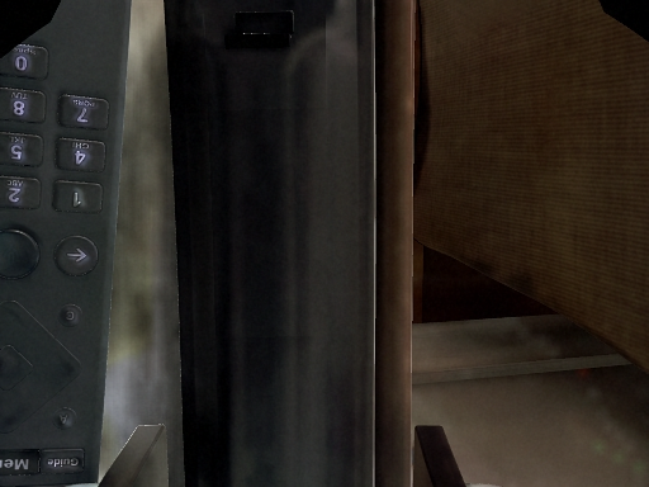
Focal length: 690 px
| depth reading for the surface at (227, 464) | 16.6 centimetres |
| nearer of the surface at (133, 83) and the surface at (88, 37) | the surface at (88, 37) |
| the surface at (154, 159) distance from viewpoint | 18.2 centimetres |
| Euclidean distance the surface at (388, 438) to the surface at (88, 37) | 12.4 centimetres |
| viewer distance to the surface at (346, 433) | 17.0 centimetres |
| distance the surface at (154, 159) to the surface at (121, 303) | 4.0 centimetres |
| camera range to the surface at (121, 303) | 18.5 centimetres |
